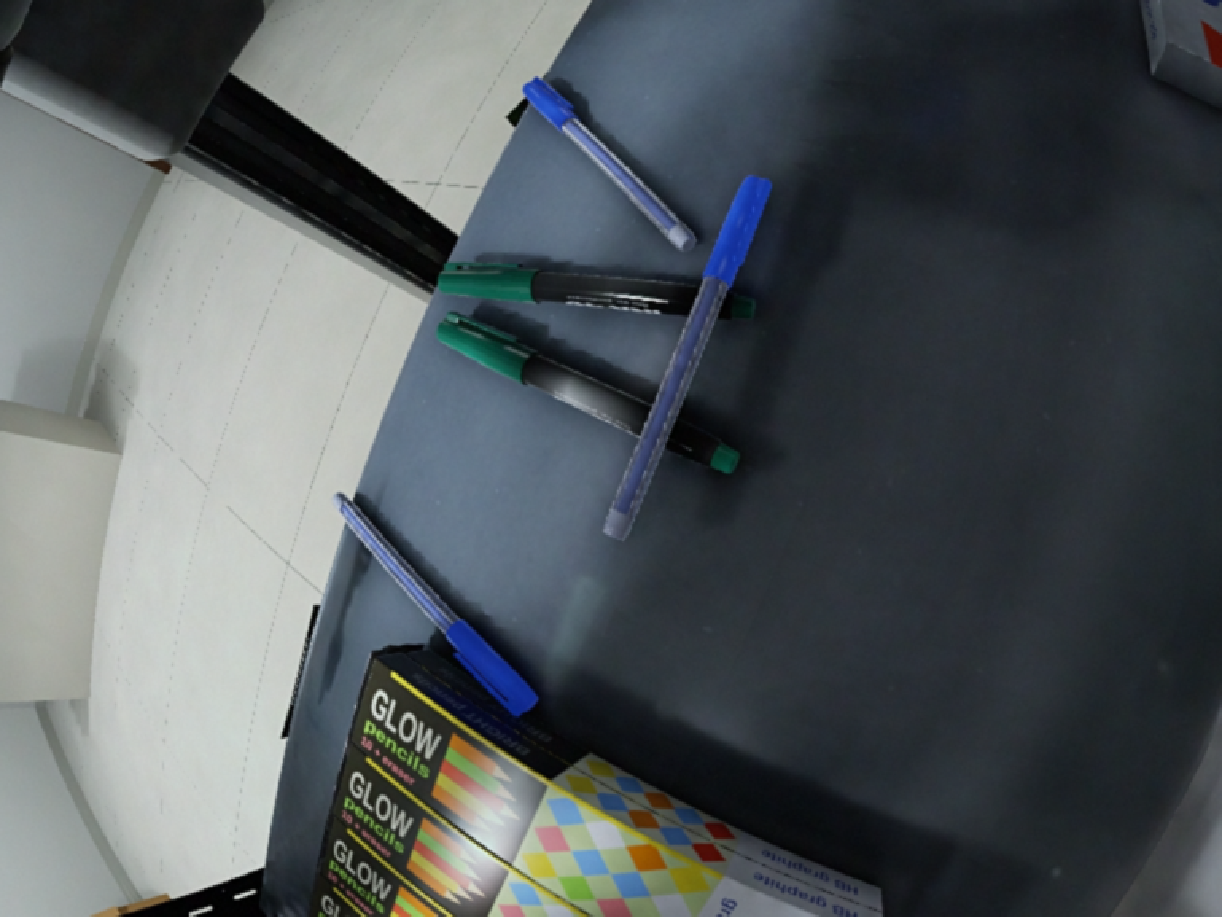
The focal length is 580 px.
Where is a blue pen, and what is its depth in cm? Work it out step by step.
Location: (710, 308)
Opposite edges: (612, 538), (718, 278)
Span in pixels = sqrt((718 - 612)^2 + (538 - 278)^2) = 281 px
Real span: about 9.4 cm
Distance = focal length * real span / span in pixels = 580 * 9.4 / 281 = 19.4 cm
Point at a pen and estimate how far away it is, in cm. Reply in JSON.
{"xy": [603, 408], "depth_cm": 20.6}
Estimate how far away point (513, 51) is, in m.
1.520
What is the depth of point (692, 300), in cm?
20.0
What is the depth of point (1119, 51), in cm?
14.9
